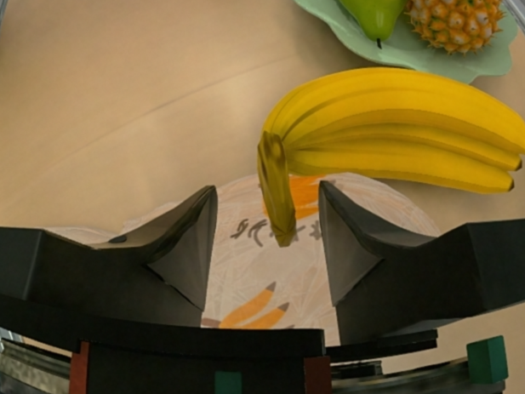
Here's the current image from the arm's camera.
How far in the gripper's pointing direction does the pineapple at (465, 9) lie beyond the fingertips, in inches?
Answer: About 4.9 inches.
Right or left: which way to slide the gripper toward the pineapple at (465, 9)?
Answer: Right.
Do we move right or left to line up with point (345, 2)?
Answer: Right.
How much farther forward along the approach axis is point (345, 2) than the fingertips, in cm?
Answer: About 18.6 centimetres.
